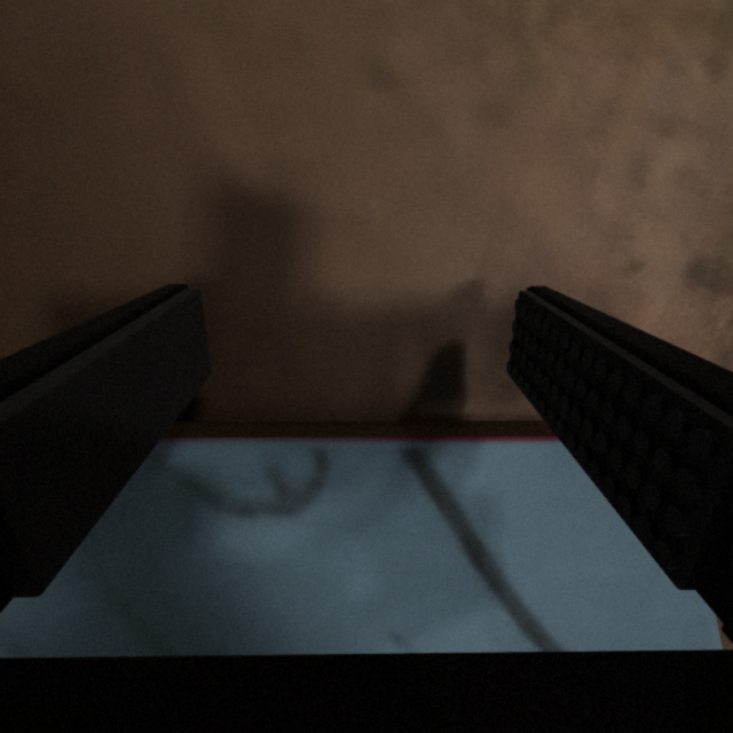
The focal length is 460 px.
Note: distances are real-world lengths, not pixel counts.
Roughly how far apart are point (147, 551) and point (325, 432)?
58mm

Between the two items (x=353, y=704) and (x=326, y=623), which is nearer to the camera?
(x=353, y=704)

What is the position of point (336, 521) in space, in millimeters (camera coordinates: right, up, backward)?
(-8, -42, -124)

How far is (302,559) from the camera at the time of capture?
12.5 centimetres

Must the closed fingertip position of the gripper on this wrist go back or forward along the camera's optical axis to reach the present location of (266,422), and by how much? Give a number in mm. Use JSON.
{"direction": "forward", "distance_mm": 23}

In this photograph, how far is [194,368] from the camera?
0.095 meters

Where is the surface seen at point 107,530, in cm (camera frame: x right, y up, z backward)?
(-7.0, -4.4, -12.4)

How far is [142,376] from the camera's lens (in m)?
0.072

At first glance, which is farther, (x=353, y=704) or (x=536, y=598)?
(x=536, y=598)

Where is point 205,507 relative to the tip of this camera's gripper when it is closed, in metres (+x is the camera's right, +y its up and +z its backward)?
(-0.041, -0.049, -0.010)

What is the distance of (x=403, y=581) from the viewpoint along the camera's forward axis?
0.126 metres

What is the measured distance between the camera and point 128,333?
2.71 inches

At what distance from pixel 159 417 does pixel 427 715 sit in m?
0.071

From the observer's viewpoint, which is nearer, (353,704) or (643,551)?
(353,704)

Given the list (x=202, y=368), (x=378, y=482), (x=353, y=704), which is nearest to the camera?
(x=353, y=704)

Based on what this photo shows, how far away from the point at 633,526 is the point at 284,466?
0.277 ft

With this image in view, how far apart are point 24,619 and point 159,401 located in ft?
0.328

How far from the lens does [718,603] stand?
4.8 centimetres

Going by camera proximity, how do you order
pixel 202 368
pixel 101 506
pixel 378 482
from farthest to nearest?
pixel 378 482 → pixel 202 368 → pixel 101 506

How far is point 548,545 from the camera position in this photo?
4.94 inches

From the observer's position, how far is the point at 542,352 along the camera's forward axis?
86 millimetres

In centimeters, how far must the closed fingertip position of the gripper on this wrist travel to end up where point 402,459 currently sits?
3.9

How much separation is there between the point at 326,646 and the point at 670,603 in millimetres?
97

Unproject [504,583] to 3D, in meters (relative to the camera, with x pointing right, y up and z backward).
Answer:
(0.038, -0.060, -0.127)

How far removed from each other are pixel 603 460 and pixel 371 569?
80 millimetres

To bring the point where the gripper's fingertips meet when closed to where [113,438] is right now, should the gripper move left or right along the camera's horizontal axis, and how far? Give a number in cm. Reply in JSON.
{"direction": "left", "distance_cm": 3.3}

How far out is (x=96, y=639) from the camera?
12.8cm
